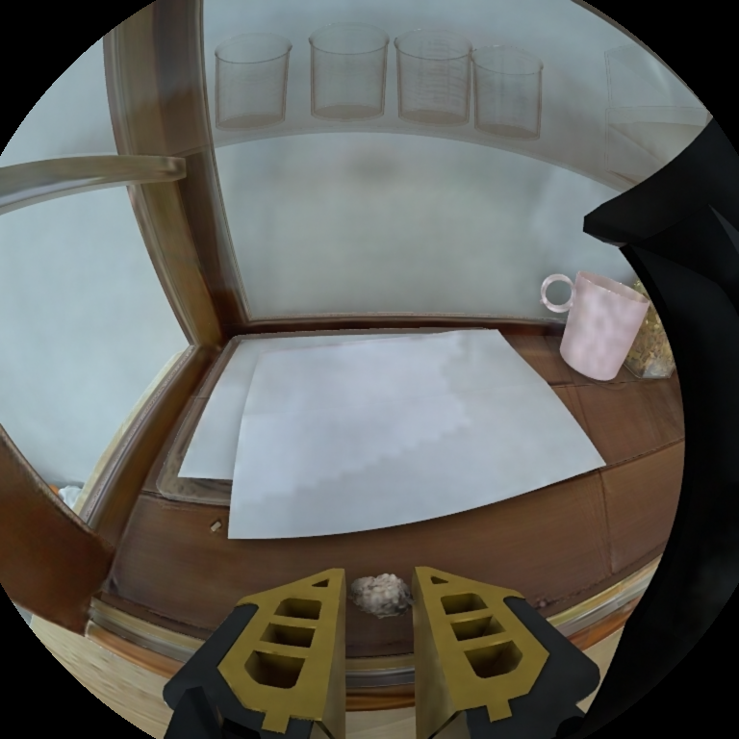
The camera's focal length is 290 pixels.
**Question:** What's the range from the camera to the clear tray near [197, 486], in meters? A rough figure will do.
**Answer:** Estimated at 0.13 meters.

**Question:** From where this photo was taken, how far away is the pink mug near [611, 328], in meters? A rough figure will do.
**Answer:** Estimated at 0.20 meters.

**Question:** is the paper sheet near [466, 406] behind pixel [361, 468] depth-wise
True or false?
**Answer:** true

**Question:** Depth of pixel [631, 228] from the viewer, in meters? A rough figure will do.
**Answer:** Pixel [631, 228] sits about 0.01 meters away.

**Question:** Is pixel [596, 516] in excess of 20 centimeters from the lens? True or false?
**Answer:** false

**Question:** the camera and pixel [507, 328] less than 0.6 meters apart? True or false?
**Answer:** true

